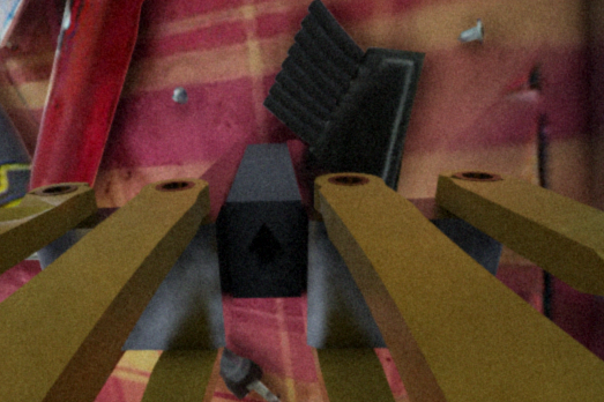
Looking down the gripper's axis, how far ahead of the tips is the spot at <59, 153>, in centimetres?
1.0 cm
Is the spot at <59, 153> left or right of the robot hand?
left
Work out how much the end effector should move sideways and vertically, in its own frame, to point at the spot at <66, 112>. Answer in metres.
0.071 m left / 0.020 m up
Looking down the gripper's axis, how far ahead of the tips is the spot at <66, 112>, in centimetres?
0.7 cm
